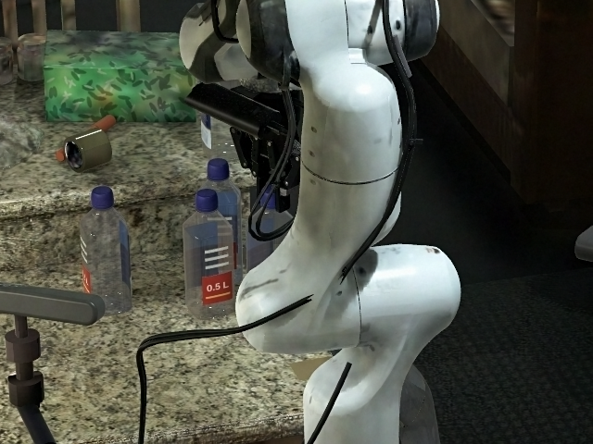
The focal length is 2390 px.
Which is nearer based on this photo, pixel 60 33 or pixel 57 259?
pixel 57 259

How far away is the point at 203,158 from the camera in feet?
11.357

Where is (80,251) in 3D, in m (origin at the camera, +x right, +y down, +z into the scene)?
(-0.310, 0.042, 3.420)

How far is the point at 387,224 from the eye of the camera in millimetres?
2592

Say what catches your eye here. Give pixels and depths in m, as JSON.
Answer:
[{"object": "brown roll", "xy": [89, 154], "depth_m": 3.397}, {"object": "blue capped water bottle", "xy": [206, 268], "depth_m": 3.232}]

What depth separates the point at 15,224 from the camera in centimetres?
337.4

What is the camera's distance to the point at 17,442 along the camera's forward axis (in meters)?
3.005

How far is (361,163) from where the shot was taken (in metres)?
2.529

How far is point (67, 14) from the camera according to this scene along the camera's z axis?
395.6 cm

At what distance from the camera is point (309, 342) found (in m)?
2.652

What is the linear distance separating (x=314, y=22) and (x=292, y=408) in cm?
70.6

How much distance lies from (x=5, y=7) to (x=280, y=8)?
149.0 centimetres

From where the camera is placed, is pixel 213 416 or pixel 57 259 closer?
pixel 213 416

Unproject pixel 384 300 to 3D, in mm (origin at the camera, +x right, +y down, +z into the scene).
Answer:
(98, 87, 2650)

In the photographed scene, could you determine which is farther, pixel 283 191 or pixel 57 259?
pixel 57 259

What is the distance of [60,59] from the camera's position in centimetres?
355.8

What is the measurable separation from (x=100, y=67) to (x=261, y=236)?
659mm

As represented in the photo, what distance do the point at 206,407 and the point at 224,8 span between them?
564mm
